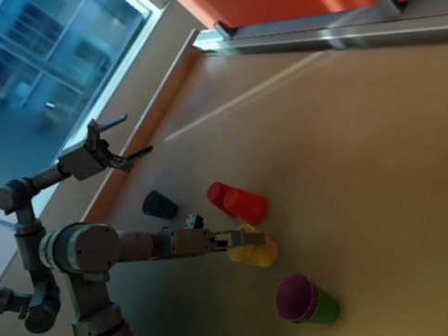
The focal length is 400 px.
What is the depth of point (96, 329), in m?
0.489
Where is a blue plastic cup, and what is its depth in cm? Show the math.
Pixel: (162, 211)
Edge pixels: (143, 200), (178, 209)
Apparent size = √((178 − 143)² + (209 − 200)²) = 36 px
Actual size ≈ 10.7 cm
Depth = focal length × actual size ÷ apparent size = 400 × 10.7 ÷ 36 = 118.9 cm
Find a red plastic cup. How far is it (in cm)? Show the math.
Pixel: (252, 209)
Edge pixels: (224, 198), (264, 213)
Apparent size = √((264 − 224)² + (213 − 198)²) = 43 px
Actual size ≈ 10.3 cm
Depth = focal length × actual size ÷ apparent size = 400 × 10.3 ÷ 43 = 95.8 cm
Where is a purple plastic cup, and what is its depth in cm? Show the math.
Pixel: (297, 298)
Edge pixels: (297, 273), (297, 320)
Apparent size = 320 − 273 = 47 px
Actual size ≈ 8.0 cm
Depth = focal length × actual size ÷ apparent size = 400 × 8.0 ÷ 47 = 68.1 cm
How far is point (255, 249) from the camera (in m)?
0.767
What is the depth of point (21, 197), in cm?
97.3
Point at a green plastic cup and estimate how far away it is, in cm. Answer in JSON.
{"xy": [327, 312], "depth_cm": 66.9}
